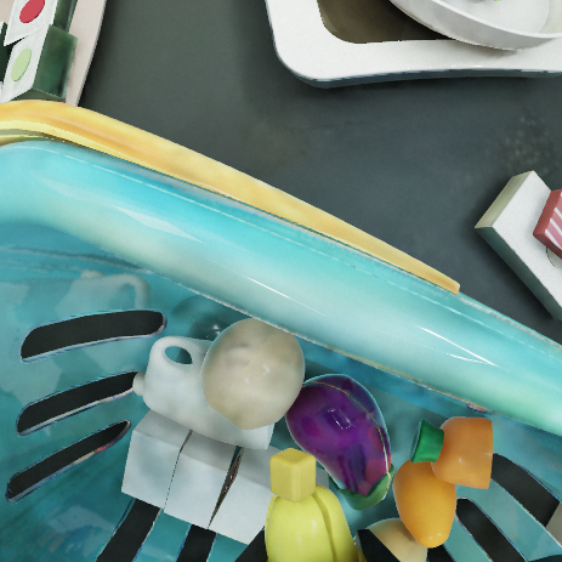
**Question:** If you measured straight from the spot at pixel (227, 111) to the yellow toy located at (299, 537) with a ruler, what would you get?
**Answer:** 6.7 inches

**Question:** the camera and the orange carrot located at (454, 464) less than 2 inches apart? (Y/N)
**Answer:** N

**Question:** For the yellow toy located at (299, 537) and the spot at pixel (406, 198), which is farther from the camera?
**Answer:** the spot at pixel (406, 198)

**Question:** What depth does the camera see the spot at pixel (227, 111) at?
**Answer:** 6.5 inches

